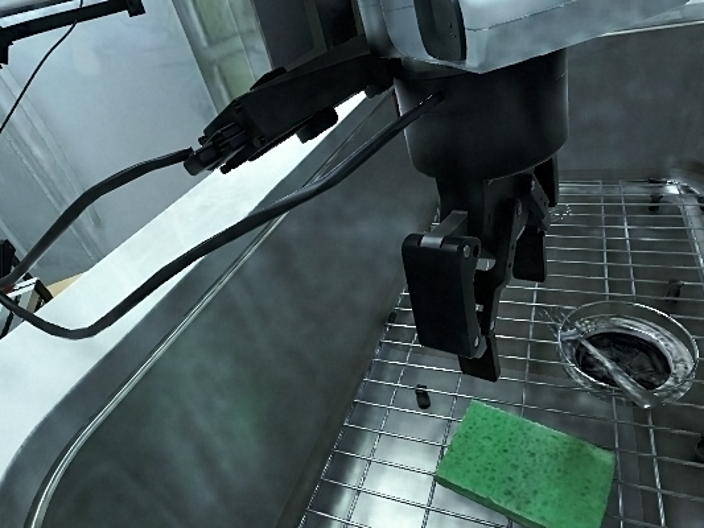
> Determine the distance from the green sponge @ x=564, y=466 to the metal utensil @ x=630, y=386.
approx. 11.0cm
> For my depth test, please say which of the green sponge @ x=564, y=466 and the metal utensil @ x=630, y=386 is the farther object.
the metal utensil
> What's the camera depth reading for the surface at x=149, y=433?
approx. 26.0cm
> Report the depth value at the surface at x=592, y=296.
approx. 52.4cm
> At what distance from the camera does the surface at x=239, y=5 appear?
approx. 167.6cm
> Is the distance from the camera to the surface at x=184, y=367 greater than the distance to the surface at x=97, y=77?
no
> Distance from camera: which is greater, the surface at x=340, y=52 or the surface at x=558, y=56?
the surface at x=340, y=52
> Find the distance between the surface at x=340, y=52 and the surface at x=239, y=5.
approx. 173.4cm
